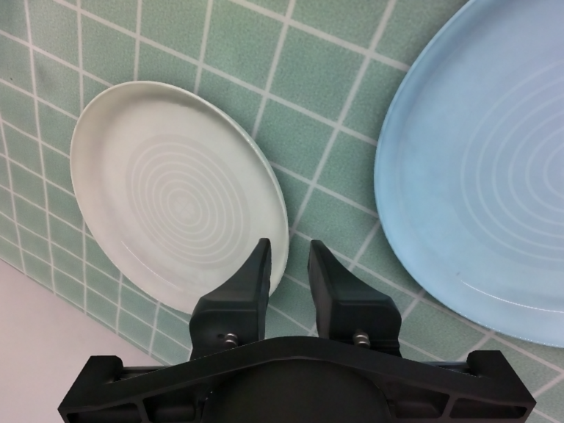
Which lies at the greater depth: the white plate near column 211, row 194 or pixel column 145, row 272?
Answer:
pixel column 145, row 272
hey which is further back, pixel column 468, row 377 or pixel column 449, row 229
Answer:
pixel column 449, row 229
What's the length of the vector from the white plate near column 211, row 194 to pixel column 145, row 272? In inches, please. Digits only.
Answer:
4.5
Does pixel column 12, row 290 or pixel column 322, row 3 sit farther from the camera?
Answer:
pixel column 12, row 290
